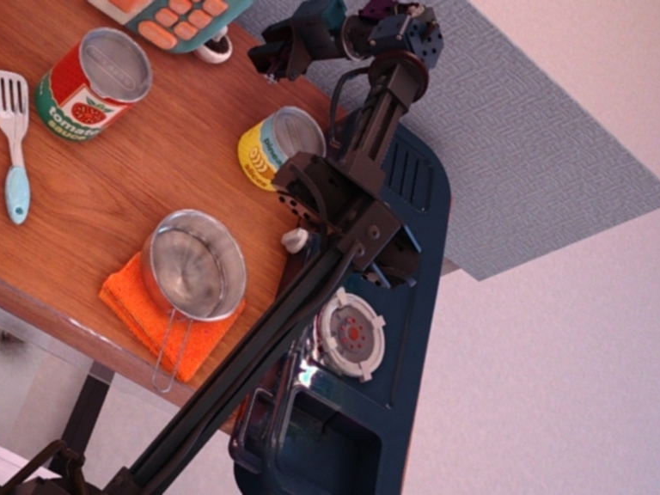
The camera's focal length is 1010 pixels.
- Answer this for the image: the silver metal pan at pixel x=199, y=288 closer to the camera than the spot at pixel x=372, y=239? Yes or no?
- No.
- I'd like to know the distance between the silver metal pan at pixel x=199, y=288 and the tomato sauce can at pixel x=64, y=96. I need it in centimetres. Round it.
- 20cm.
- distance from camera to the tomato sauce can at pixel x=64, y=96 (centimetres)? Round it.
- 81cm.
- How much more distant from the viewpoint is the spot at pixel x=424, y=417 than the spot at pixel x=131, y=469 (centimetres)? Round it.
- 149cm.
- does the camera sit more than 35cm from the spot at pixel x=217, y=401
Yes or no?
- Yes.
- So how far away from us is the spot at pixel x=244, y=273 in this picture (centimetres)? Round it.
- 89cm.
